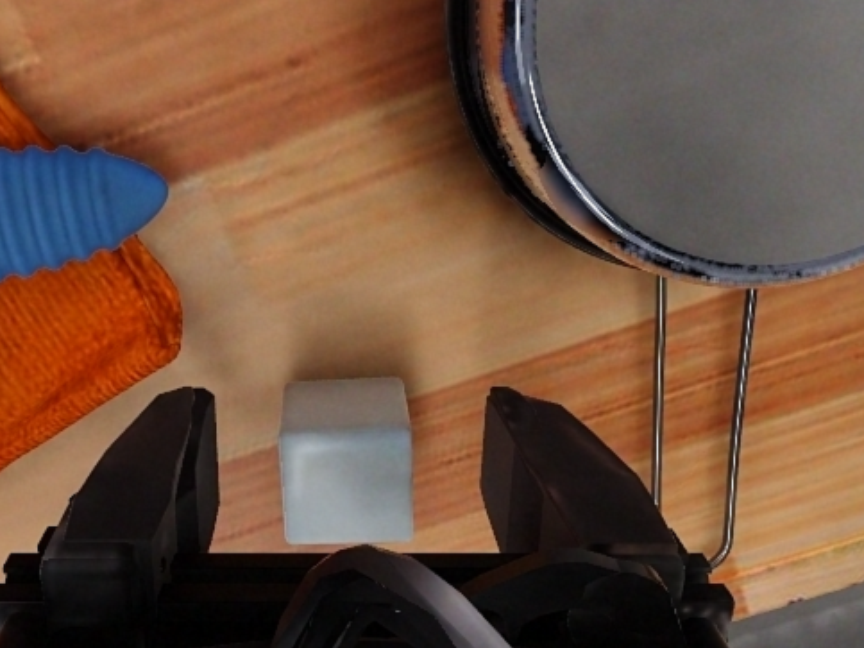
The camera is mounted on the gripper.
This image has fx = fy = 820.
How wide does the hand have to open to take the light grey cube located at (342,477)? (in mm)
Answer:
24 millimetres
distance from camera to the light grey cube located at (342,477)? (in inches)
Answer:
6.0 inches
